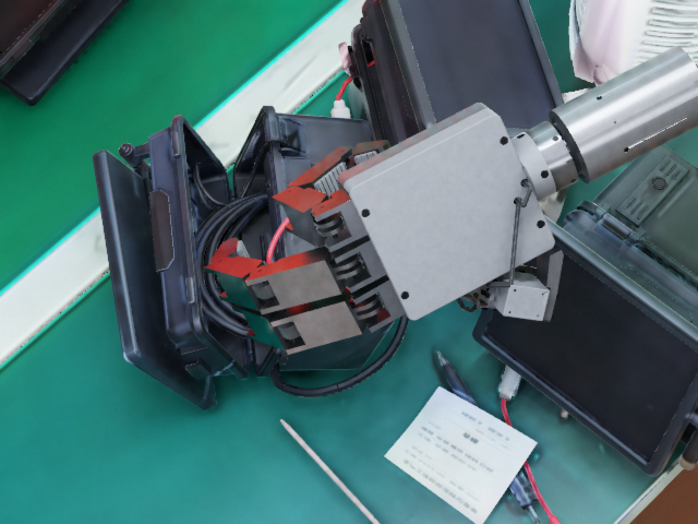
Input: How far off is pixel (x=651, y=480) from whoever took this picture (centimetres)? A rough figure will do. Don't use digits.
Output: one hundred fifty-three centimetres
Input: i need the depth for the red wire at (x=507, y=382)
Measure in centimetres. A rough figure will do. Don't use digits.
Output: one hundred fifty-six centimetres
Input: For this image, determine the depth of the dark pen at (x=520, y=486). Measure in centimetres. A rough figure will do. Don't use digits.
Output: one hundred fifty-two centimetres
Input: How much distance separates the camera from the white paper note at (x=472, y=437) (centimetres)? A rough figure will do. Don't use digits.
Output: one hundred fifty-four centimetres
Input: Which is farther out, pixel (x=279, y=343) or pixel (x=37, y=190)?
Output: pixel (x=37, y=190)
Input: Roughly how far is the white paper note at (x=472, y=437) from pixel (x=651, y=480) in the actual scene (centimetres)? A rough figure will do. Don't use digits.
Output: thirteen centimetres
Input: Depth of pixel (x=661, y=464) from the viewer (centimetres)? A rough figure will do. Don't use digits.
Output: one hundred forty-seven centimetres
